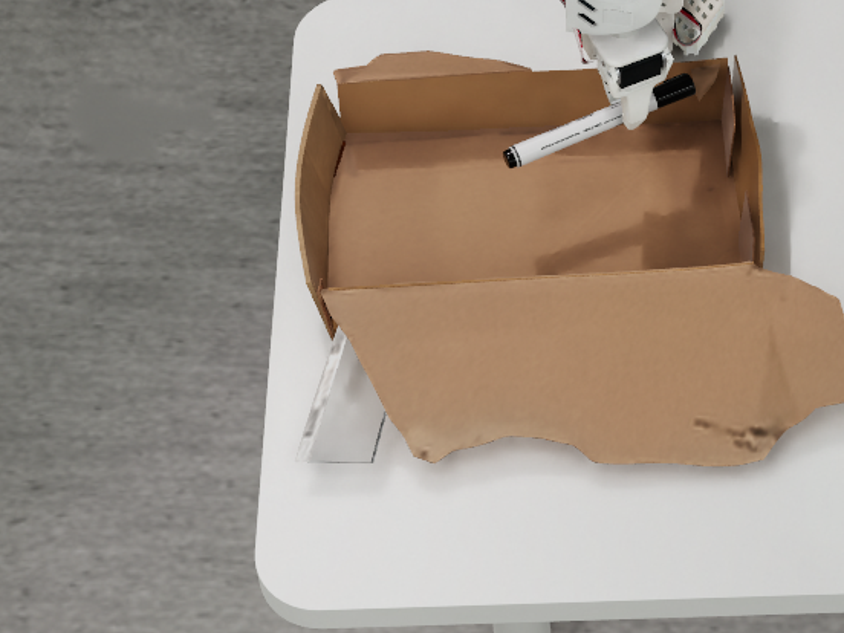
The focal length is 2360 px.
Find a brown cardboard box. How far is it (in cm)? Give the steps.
Location: (577, 327)
Edge pixels: (301, 256), (764, 259)
Size in pixels = sqrt((764 - 301)^2 + (259 - 256)^2) = 463 px
Real size ≈ 32.5 cm
Depth = focal length * real size / size in pixels = 2360 * 32.5 / 463 = 165.7 cm
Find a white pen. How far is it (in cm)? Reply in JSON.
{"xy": [526, 152], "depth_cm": 164.7}
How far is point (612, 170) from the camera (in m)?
1.741
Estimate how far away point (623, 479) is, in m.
1.578
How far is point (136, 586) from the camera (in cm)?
239.6
